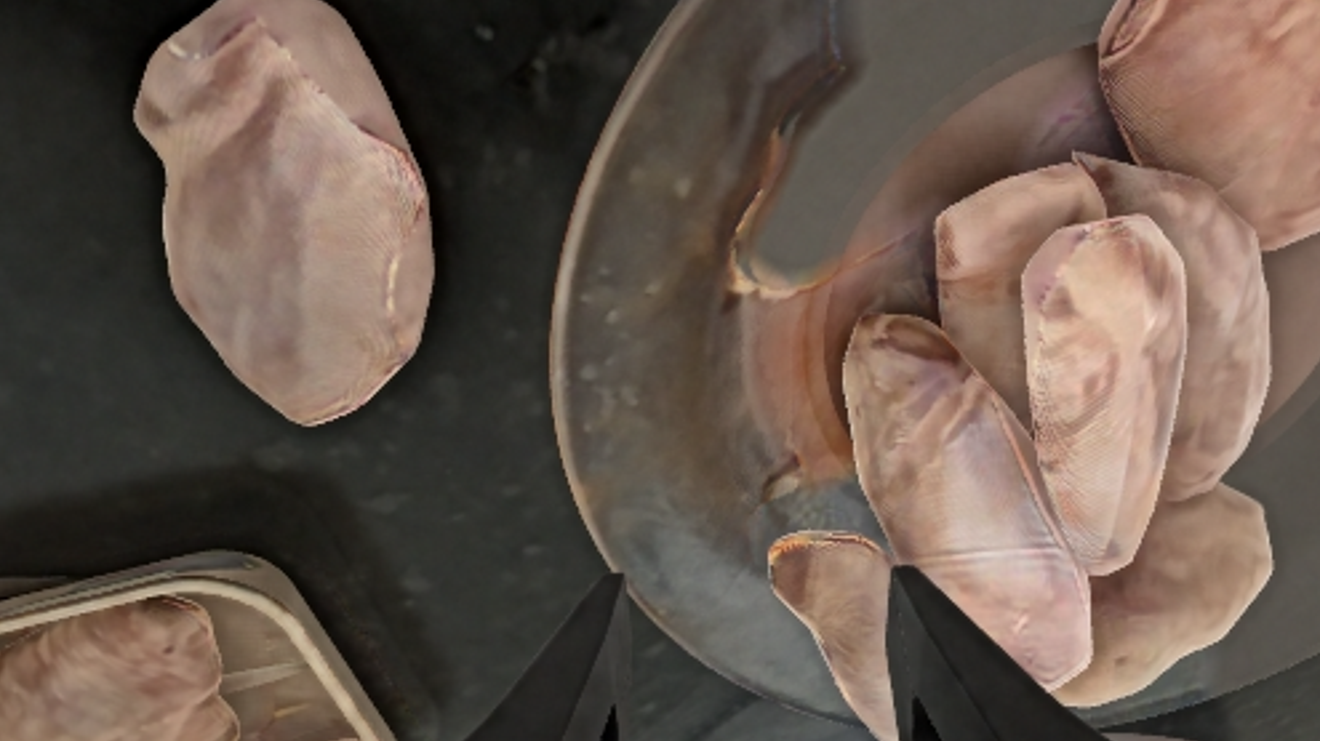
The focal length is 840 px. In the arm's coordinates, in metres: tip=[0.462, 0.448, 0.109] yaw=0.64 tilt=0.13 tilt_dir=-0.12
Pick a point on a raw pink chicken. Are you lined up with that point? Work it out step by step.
Raw pink chicken: pixel (1265, 113)
Spot straight below the gripper: (713, 348)
Offset right in the picture ~ 0.101 m
Offset up in the picture ~ 0.040 m
Picture right, in the arm's axes = (cos(yaw), sin(yaw)) = (cos(0.64), sin(0.64)) = (0.802, 0.597)
Picture up, in the arm's axes = (-sin(yaw), cos(yaw)) = (-0.597, 0.802)
Move = offset right * picture right + offset up * picture up = 0.101 * (0.802, 0.597) + 0.040 * (-0.597, 0.802) = (0.057, 0.092) m
Target = tip + move = (0.462, 0.448) + (0.057, 0.092) = (0.519, 0.540) m
Length of the move = sqrt(0.057**2 + 0.092**2) = 0.108 m
Lined up (within 0.02 m)? 0.108 >= 0.02, so no
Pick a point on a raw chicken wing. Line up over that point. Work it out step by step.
Raw chicken wing: pixel (268, 142)
Spot straight below the gripper: (713, 348)
Offset right in the picture ~ -0.071 m
Offset up in the picture ~ 0.043 m
Picture right, in the arm's axes = (cos(yaw), sin(yaw)) = (cos(0.64), sin(0.64)) = (0.802, 0.597)
Picture up, in the arm's axes = (-sin(yaw), cos(yaw)) = (-0.597, 0.802)
Move = offset right * picture right + offset up * picture up = -0.071 * (0.802, 0.597) + 0.043 * (-0.597, 0.802) = (-0.083, -0.008) m
Target = tip + move = (0.462, 0.448) + (-0.083, -0.008) = (0.379, 0.440) m
Length of the move = sqrt((-0.083)**2 + (-0.008)**2) = 0.083 m
Lined up already (within 0.02 m)? 0.083 >= 0.02, so no
